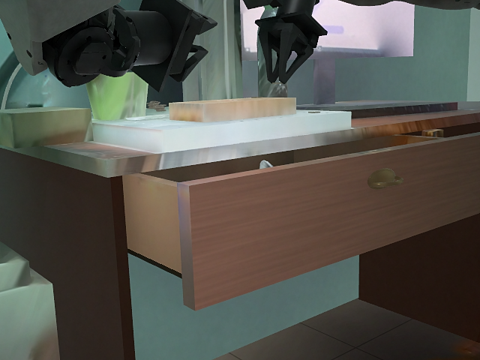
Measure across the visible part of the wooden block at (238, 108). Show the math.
Real size ≈ 20.0 cm
Edge pixels: (169, 113), (296, 105)
Apparent size = √((296 - 169)² + (113 - 105)²) = 127 px
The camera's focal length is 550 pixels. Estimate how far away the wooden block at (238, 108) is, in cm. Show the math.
Depth = focal length · real size / apparent size = 550 · 20.0 / 127 = 86.6 cm
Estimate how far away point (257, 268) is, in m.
0.611
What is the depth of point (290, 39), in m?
0.849
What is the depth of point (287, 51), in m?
0.855
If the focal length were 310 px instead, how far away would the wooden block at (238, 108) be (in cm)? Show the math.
Depth = focal length · real size / apparent size = 310 · 20.0 / 127 = 48.8 cm
